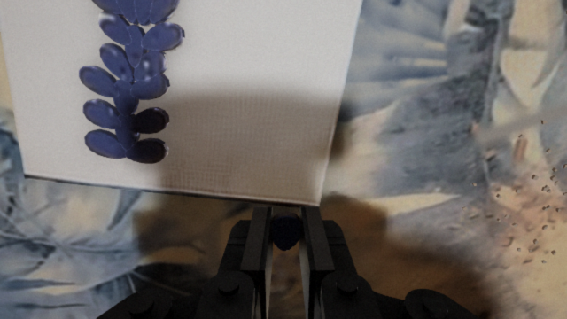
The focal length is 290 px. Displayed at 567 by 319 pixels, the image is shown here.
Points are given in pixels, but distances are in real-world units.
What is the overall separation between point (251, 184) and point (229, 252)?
0.061 metres

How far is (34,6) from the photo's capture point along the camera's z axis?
119 mm

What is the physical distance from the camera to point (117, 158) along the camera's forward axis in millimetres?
137

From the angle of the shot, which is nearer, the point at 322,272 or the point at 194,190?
the point at 322,272

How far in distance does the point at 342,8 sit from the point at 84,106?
11.9cm

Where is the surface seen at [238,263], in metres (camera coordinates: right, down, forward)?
(-0.013, 0.030, 0.085)

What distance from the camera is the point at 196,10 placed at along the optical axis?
0.121 metres

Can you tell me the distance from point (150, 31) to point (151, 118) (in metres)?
0.036

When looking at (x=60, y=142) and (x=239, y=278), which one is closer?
(x=239, y=278)

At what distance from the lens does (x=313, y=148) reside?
143 millimetres

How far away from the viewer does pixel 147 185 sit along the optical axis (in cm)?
14.7

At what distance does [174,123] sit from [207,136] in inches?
0.63

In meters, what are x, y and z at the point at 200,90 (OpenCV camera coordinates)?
(-0.037, -0.031, 0.132)

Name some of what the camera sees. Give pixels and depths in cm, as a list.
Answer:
- blue petal flower [149, 66]: 12.4 cm

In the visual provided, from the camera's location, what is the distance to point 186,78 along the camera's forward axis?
0.130 metres

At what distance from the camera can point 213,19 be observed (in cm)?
12.3

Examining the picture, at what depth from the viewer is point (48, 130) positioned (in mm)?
137

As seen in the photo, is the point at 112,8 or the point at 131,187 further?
the point at 131,187
